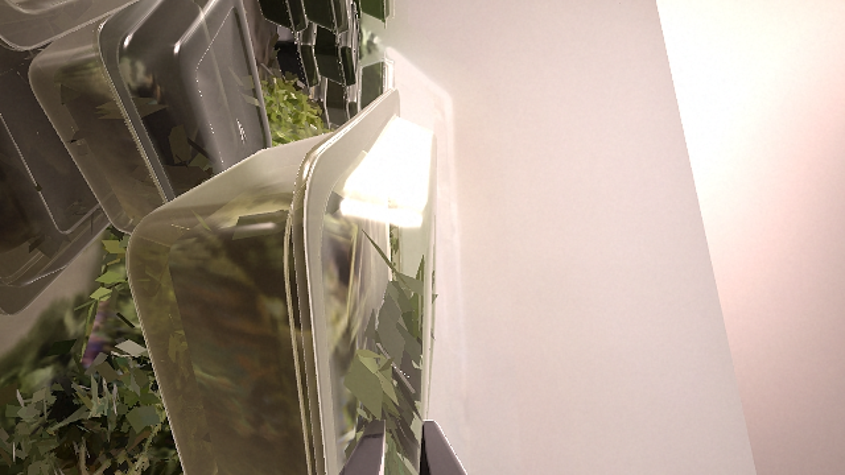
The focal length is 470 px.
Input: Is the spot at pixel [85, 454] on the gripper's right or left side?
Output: left
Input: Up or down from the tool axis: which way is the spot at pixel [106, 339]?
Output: down
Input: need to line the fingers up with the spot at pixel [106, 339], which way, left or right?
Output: left
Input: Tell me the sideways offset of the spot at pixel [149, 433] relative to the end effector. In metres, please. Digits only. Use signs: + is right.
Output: -0.164
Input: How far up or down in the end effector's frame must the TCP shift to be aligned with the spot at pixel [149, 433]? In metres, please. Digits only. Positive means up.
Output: -0.147
